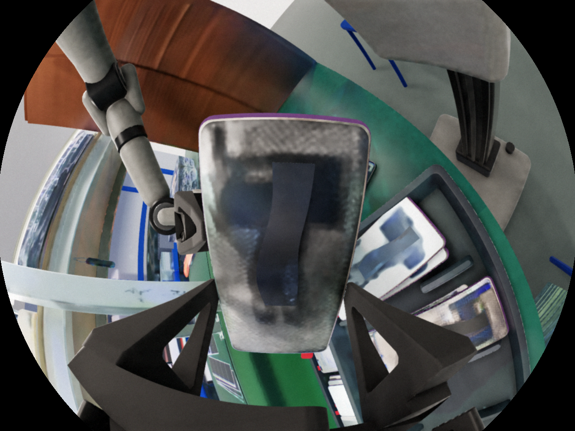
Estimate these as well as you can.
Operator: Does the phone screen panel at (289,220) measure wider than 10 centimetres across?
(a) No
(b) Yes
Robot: (a)
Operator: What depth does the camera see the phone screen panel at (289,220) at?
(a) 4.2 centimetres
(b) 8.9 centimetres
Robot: (b)
